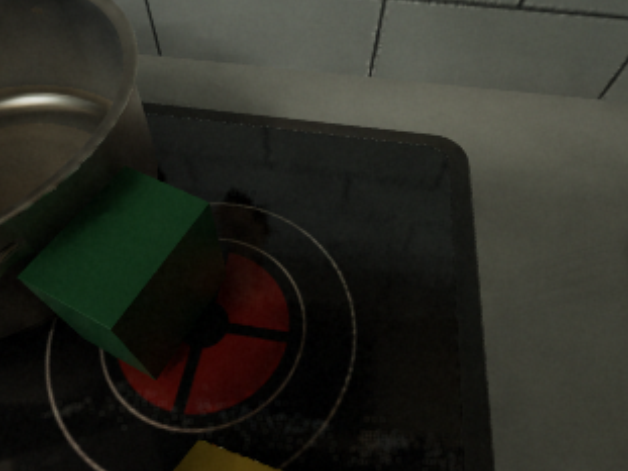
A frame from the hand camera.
[request] Which sits further from the lens, the green block at x=154, y=281 or the point at x=267, y=178?
[reply] the point at x=267, y=178
[request] Of the point at x=106, y=231 and the point at x=534, y=186, which sits deeper in the scene?
[reply] the point at x=534, y=186
[request] What distance separates the point at x=25, y=393 from the camera?
[reply] approximately 4.5 in
[request] What's the depth of the point at x=318, y=51 in this frame?
[reply] approximately 7.7 in
[request] In the actual world, the point at x=291, y=368 is how far from the green block at x=154, y=281?
[reply] approximately 1.9 in
[request] I want to know how far the point at x=540, y=328 is from the camera.
[reply] approximately 5.5 in
[request] Would you say the point at x=291, y=368 lies more than 10 in from where the camera is?
[reply] no
